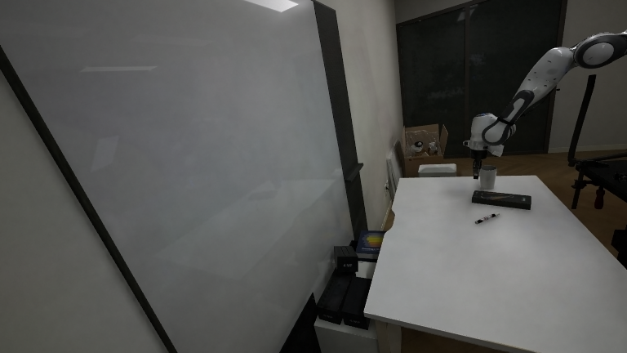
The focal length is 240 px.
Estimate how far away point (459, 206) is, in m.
1.321
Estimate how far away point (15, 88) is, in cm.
35.1
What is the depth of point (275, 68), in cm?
91.6
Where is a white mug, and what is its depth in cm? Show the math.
Pixel: (488, 182)
Edges: (485, 189), (489, 165)
Size in the image = √((489 − 485)² + (189 − 165)²) = 24 px
Actual size ≈ 15.0 cm
Depth = focal length × actual size / size in the image = 240 × 15.0 / 24 = 150.0 cm
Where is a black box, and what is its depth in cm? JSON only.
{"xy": [346, 255], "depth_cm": 117.9}
